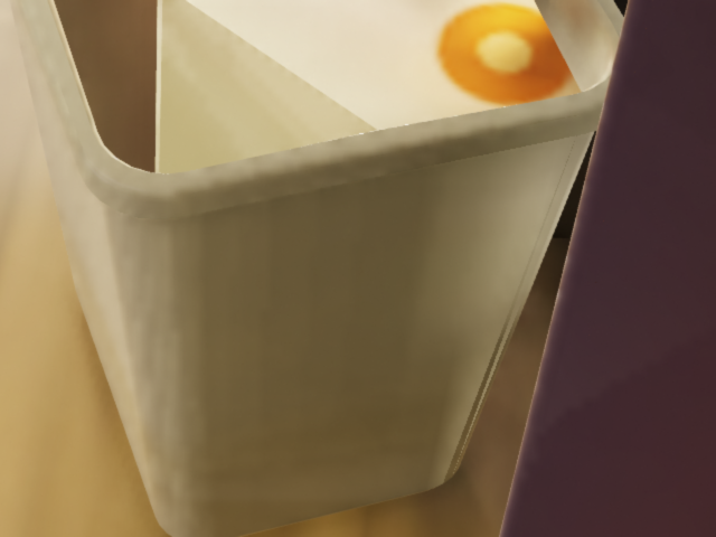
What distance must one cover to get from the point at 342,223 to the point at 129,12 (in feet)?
0.666

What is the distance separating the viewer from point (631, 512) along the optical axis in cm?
32.3

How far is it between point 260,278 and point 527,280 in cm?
11.1

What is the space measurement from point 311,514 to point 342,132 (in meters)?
0.236

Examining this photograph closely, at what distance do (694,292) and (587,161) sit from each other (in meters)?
0.571

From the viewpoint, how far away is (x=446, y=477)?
79.4 cm

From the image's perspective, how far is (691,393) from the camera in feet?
0.949

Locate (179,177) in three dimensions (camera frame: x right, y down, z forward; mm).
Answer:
(-52, -27, 542)

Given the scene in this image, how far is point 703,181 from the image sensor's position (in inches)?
10.04

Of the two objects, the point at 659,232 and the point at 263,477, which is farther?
the point at 263,477

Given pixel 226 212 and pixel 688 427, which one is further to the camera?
pixel 226 212

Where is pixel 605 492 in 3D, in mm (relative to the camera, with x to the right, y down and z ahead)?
(43, 39, 324)

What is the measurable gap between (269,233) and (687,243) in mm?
328

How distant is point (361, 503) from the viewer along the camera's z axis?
0.789m

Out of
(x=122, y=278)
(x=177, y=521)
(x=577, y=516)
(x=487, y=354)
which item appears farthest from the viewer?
(x=177, y=521)

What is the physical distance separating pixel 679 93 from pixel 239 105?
0.396 m

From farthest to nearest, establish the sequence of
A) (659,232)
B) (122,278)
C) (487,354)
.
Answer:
(487,354) → (122,278) → (659,232)

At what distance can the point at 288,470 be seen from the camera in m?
0.738

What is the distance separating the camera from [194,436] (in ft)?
2.259

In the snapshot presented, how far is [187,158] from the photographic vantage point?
68.2 centimetres

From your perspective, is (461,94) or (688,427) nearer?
(688,427)

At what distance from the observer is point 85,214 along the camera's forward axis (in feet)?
2.207

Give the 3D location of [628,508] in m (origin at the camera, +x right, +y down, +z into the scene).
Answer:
(0.047, 0.042, 0.323)
